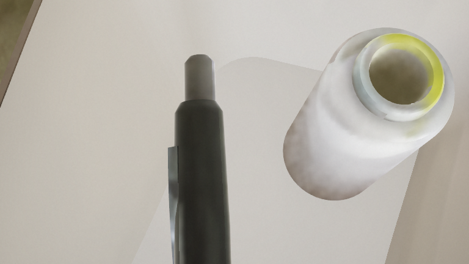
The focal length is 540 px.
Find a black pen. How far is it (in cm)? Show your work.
Location: (204, 234)
Edge pixels: (167, 161), (225, 158)
Size in the image = √((225 − 167)² + (161 − 158)²) = 58 px
True size ≈ 1.3 cm
Distance from the camera = focal length × true size / size in the image = 540 × 1.3 / 58 = 12.1 cm
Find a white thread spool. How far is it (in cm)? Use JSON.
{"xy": [335, 144], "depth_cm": 17.7}
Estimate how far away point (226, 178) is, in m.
0.117
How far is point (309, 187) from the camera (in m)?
0.243
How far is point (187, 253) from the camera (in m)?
0.111
